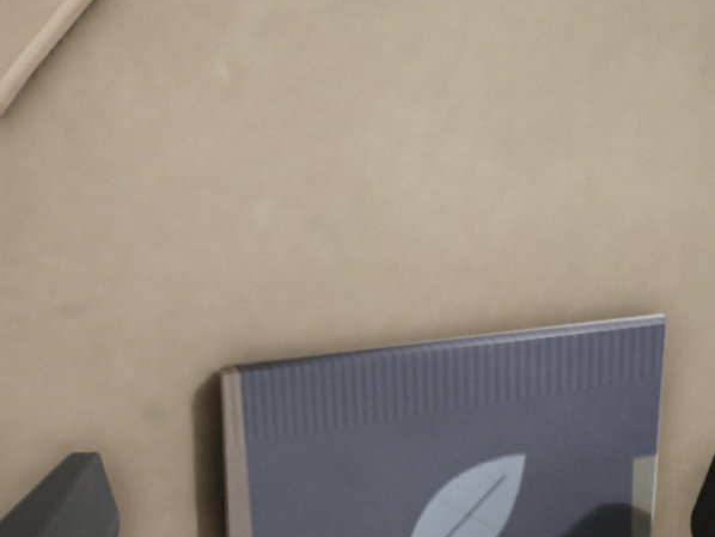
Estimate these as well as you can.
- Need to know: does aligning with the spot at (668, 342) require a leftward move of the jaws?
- Nope.
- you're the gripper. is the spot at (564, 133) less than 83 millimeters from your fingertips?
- Yep.
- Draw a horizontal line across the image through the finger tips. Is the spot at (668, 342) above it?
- Yep.
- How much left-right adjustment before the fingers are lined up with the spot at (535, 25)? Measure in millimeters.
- Right by 15 millimeters.
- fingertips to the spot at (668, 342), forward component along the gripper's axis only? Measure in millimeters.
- 14 millimeters.
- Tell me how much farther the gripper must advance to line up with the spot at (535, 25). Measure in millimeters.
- 31 millimeters.
